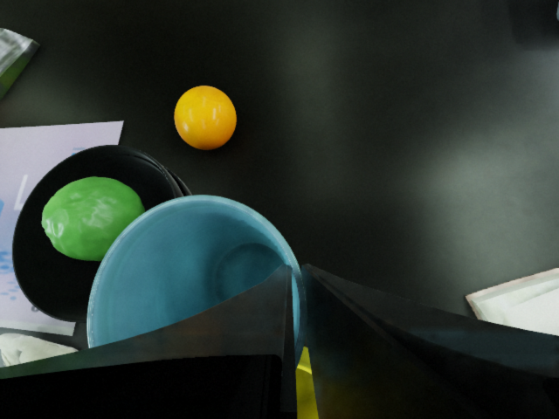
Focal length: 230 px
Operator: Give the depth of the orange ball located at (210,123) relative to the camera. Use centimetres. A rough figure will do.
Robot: 27 cm
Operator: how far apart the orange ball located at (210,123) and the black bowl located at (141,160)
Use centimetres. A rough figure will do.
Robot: 9 cm
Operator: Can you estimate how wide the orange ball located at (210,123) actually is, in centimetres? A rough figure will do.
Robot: 7 cm
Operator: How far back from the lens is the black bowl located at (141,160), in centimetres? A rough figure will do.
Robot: 24 cm
